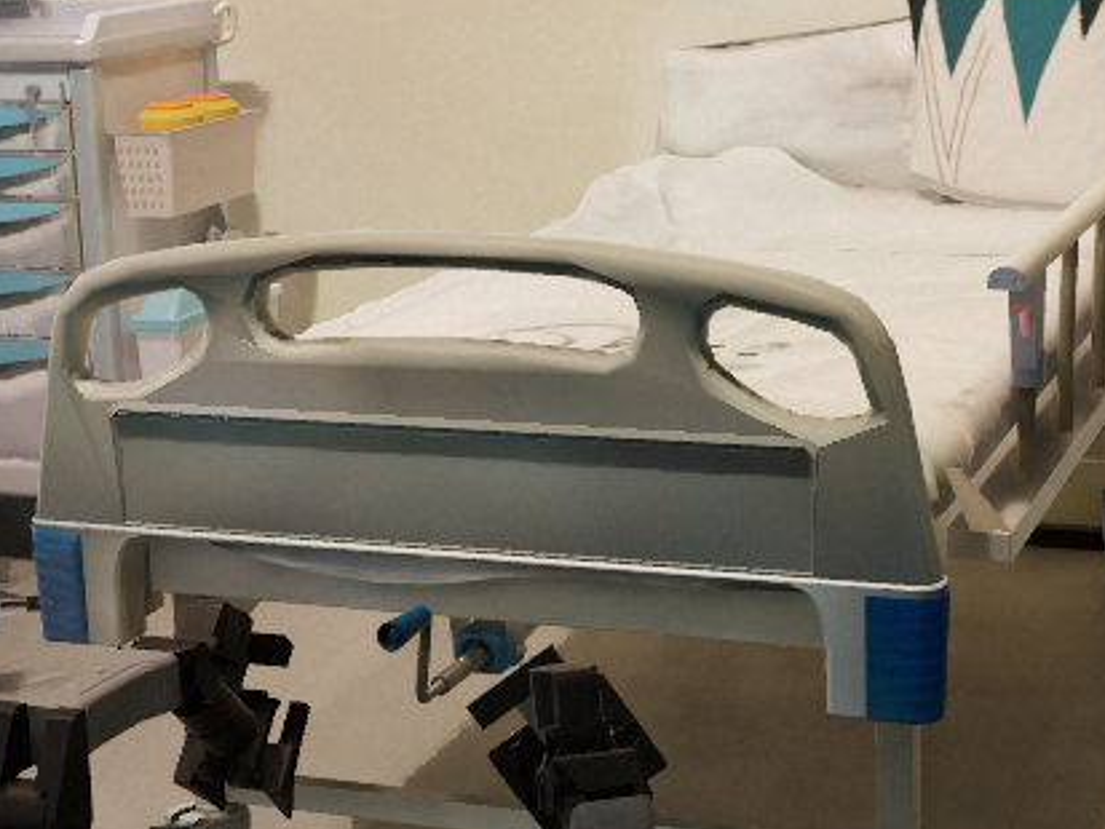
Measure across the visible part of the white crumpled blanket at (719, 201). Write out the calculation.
Actual size: about 39.7 cm
Edge pixels: (581, 201), (832, 201)
Size in pixels = 832 - 581 = 251 px
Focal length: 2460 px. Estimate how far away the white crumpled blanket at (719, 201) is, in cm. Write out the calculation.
Distance from the camera = focal length * actual size / size in pixels = 2460 * 39.7 / 251 = 389.1 cm
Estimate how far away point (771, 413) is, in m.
2.181
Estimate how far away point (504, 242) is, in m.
2.236
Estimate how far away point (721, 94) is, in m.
4.011
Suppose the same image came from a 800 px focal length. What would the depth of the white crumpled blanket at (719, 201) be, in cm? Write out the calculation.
Distance from the camera = focal length * actual size / size in pixels = 800 * 39.7 / 251 = 126.5 cm
